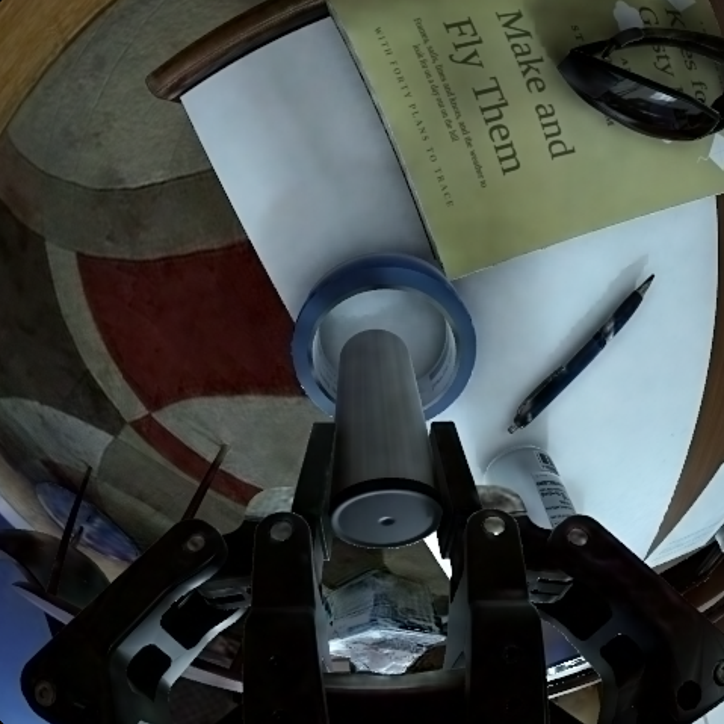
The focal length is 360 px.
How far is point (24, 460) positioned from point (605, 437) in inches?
69.98

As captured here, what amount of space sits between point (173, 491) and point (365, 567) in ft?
2.263

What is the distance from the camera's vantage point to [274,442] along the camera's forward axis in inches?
31.14

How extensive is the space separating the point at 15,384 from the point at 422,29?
1.324m

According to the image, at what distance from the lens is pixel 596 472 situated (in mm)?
257

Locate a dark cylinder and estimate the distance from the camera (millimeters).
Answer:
(393,437), 93 millimeters

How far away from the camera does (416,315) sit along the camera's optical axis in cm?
19.0

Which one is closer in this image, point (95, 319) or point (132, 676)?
point (132, 676)

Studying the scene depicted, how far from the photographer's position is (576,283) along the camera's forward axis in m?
0.175

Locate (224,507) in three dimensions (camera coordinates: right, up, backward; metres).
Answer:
(-0.410, -0.430, -0.942)

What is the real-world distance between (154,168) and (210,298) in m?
0.268

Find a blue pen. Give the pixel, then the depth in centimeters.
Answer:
(526,414), 21.3 centimeters

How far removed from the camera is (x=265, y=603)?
0.165ft

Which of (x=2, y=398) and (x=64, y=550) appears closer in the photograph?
(x=64, y=550)

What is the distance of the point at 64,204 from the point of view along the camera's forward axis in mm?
503

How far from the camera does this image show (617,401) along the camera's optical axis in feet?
0.712

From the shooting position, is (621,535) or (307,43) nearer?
(307,43)

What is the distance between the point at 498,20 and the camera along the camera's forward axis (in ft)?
0.278

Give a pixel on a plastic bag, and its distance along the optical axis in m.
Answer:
(393, 653), 0.926 m

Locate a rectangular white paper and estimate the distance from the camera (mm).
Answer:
(715,508), 323 mm

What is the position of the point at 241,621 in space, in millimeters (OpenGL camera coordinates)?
(-448, -950, -1006)
